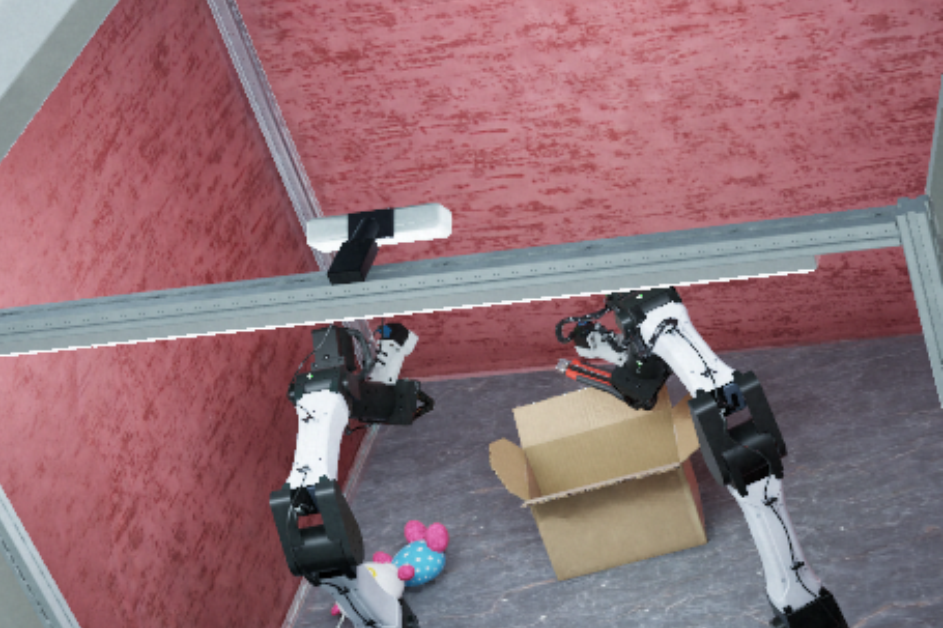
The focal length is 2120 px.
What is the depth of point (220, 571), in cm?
321.6
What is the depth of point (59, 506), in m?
2.84
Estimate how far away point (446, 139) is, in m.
3.42
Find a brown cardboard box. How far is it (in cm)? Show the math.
Location: (616, 490)
Opposite edges: (580, 389), (623, 563)
Size in pixels = √((623 − 580)² + (563 − 389)²) = 179 px
Real size ≈ 26.6 cm
Depth = focal length × real size / size in pixels = 2120 × 26.6 / 179 = 315.0 cm
